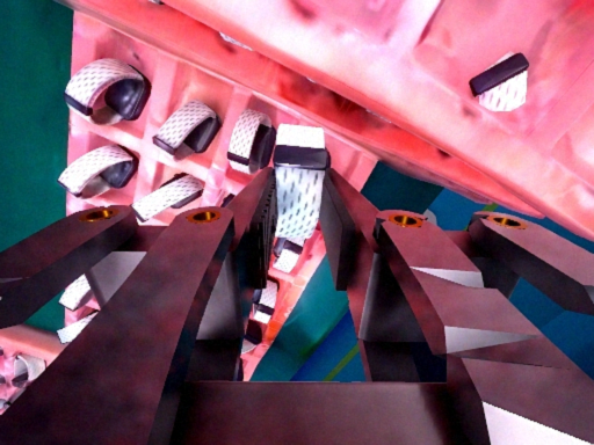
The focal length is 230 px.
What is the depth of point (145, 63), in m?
0.240
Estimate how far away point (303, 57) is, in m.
0.105
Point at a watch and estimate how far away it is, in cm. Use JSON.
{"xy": [294, 166], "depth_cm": 9.0}
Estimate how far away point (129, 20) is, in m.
0.159
